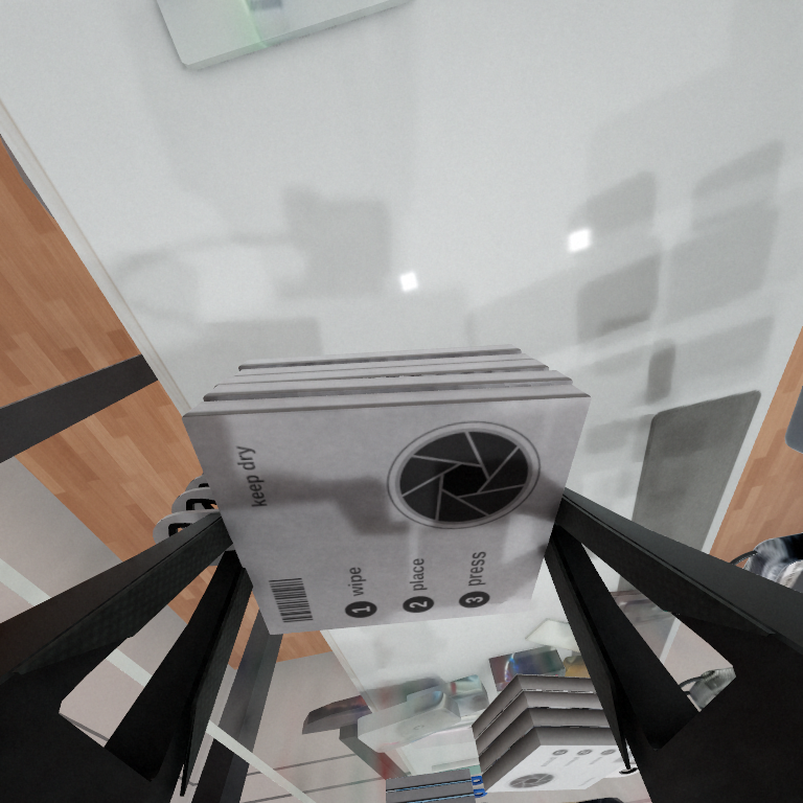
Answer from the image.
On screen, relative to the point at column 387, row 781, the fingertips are higher.
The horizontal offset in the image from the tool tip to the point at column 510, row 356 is 0.038 metres right.
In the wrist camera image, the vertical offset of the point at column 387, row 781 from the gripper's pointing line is 0.427 metres down.
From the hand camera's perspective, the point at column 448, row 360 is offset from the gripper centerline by 0.046 metres up.
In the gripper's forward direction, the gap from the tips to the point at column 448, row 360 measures 0.015 metres.
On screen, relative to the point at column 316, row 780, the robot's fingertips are higher.
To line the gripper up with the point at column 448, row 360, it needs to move 0.017 metres right.
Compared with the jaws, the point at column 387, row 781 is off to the left.
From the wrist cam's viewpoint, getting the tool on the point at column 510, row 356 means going up.
